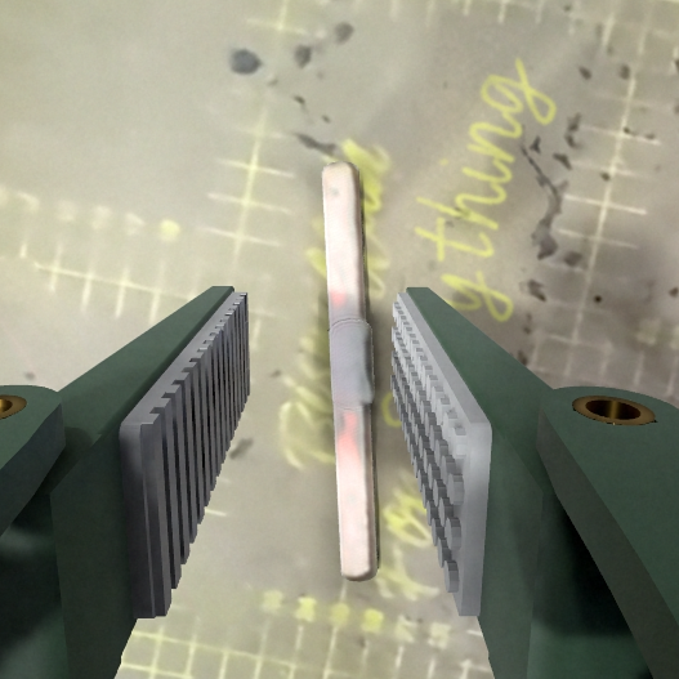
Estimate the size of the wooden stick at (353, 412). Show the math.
Actual size ≈ 12.5 cm
Edge pixels: (342, 161), (361, 581)
Size in the image = √((361 - 342)² + (581 - 161)²) = 420 px
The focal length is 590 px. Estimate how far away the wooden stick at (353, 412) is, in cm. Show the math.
Distance = focal length × actual size / size in the image = 590 × 12.5 / 420 = 17.6 cm
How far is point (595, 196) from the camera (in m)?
0.177
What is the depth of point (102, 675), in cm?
5.2
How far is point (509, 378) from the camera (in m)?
0.068
